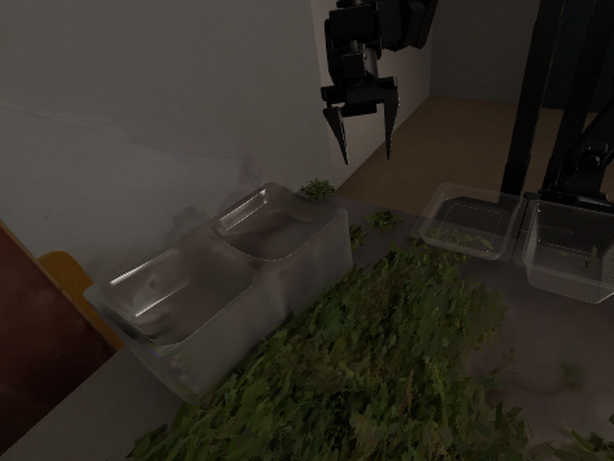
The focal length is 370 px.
What's the depth to the clear plastic container near (549,229) (centimetres)? No need to be exact. Format: JSON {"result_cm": 43}
How far from the camera would you say the point at (196,420) is (centimetres)? No need to be exact. Format: JSON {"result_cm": 31}
Give the depth of the point at (404,346) relative to the camera. Give it in centimetres. No need to be exact. Format: JSON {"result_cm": 35}
